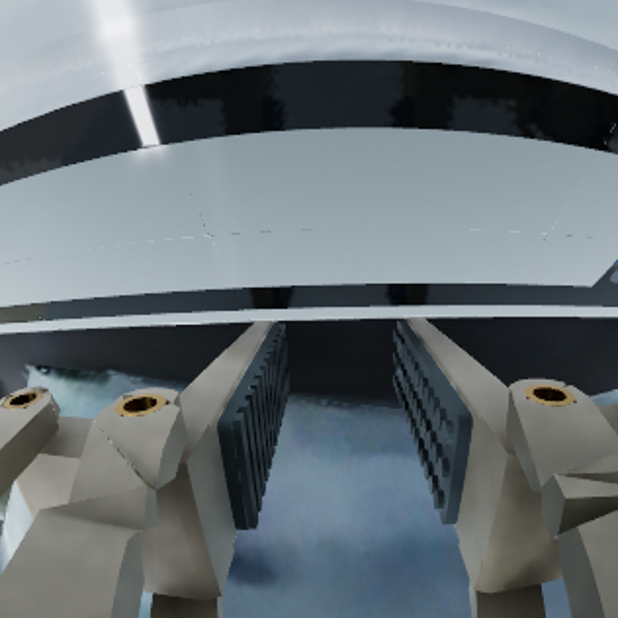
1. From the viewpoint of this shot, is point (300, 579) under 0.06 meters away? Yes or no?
No.
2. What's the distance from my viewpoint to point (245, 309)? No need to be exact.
~0.10 meters.
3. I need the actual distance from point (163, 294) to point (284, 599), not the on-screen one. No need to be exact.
~0.07 meters.
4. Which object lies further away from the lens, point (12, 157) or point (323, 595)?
Point (323, 595).
